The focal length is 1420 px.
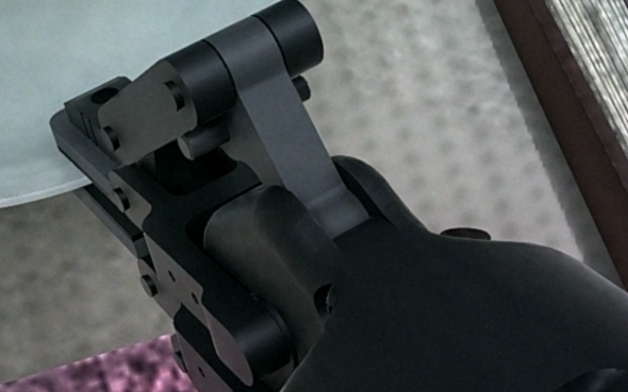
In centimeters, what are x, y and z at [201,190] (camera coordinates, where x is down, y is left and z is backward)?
(-0.1, 2.1, -26.9)

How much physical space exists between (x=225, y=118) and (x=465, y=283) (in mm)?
52

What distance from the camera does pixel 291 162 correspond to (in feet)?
0.737

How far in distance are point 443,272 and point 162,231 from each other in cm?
7.0

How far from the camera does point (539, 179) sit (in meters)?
0.417

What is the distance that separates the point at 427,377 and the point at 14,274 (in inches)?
8.26

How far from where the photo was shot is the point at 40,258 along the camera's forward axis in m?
0.383

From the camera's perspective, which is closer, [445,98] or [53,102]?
[53,102]

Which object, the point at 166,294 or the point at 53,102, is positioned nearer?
the point at 166,294

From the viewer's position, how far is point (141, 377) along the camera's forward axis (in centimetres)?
37.1

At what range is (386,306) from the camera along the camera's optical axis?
0.205 metres

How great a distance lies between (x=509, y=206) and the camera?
412 millimetres

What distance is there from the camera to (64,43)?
34.8 centimetres

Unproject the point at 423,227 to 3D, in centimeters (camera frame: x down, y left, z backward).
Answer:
(0.5, -1.7, -22.0)

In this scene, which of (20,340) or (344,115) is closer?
(20,340)

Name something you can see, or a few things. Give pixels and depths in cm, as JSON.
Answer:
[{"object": "folding fan", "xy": [616, 67], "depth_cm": 41.0}]

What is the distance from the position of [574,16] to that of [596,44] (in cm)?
1.1

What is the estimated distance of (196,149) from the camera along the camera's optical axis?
0.232 meters
